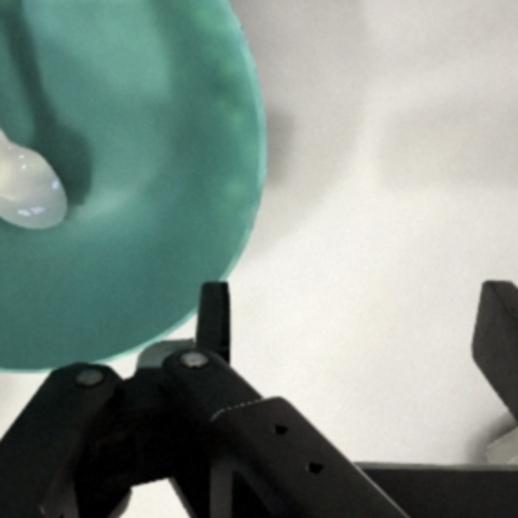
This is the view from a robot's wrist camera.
what's the in-plane offset to the white plastic spoon at (8, 191) from the tool tip's line
Measure in cm. A rough figure will do.

11 centimetres to the left, 1 centimetre up

quick check: the surface at (153, 136) left or right of the tool tip

left

Robot self-check: advance 10 centimetres in gripper direction; still short of the white plastic spoon at (8, 191)?

no

what is distance of the surface at (153, 136) to the camera
Measure in cm. A rough figure will do.

approximately 25 centimetres

From where the fingers are now, what move reaches the surface at (243, 154)? Give all three directions. Measure in cm. A rough figure will do.

3 centimetres to the left, 3 centimetres up, 5 centimetres forward

